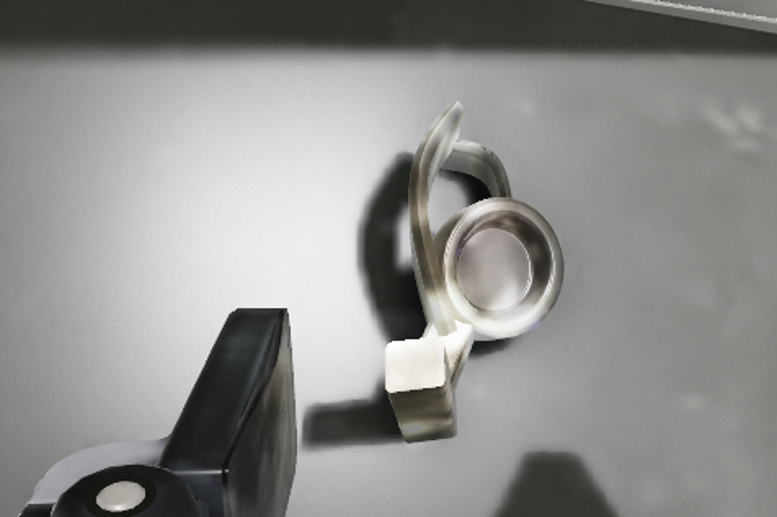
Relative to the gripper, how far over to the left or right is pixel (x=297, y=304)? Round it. 0.04 m to the left
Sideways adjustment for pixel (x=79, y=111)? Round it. 0.08 m to the left
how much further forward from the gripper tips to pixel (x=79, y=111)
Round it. approx. 0.07 m
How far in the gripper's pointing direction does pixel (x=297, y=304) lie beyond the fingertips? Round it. approx. 0.05 m
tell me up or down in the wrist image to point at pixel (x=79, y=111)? up
